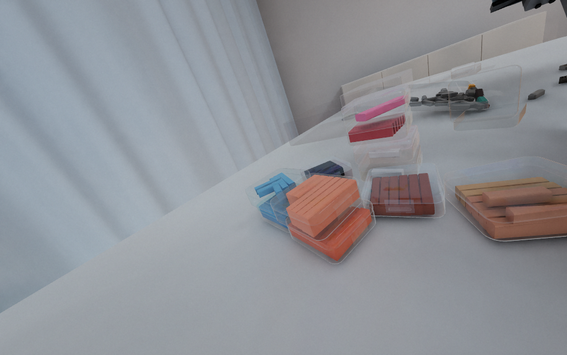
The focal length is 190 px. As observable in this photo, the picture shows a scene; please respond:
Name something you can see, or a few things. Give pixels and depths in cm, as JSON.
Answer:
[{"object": "clear container", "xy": [477, 110], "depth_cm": 20.9}]

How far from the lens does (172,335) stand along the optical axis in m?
0.120

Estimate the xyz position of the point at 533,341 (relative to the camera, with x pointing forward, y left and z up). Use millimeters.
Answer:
(69, -92, -60)

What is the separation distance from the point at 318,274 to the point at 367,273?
0.030 metres

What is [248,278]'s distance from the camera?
141 mm

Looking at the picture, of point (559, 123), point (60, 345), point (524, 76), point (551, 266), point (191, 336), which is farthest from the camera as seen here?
point (524, 76)

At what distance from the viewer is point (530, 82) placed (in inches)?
12.16

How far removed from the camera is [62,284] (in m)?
0.236

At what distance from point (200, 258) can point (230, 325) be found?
0.088m

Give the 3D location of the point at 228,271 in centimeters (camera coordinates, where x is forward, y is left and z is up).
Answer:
(15.5, 4.6, -7.8)

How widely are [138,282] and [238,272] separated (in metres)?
0.116

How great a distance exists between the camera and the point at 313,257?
13.8cm

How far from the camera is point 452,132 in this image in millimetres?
242

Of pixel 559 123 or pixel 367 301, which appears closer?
pixel 367 301

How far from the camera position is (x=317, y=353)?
87 mm

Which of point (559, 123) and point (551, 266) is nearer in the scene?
point (551, 266)

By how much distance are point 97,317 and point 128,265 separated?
66 mm

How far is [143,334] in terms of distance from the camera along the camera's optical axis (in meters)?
0.129
